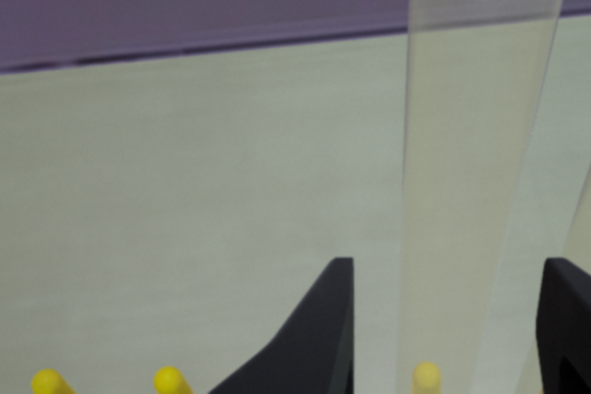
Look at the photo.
**Question:** Compute the lateral displacement of the point at (155, 75) from the center of the fingertips. Round it.
**Answer:** left: 11 centimeters

**Question:** How long is a straight line from the fingertips to the clear empty test tube at (446, 262)? Round it.
**Answer:** 2 centimeters

**Question:** Where's the point at (65, 155) relative to the claw, left or right?
**Answer:** left

**Question:** how far do I still have to push forward to be even with the point at (65, 155)
Round it.
**Answer:** 21 centimeters

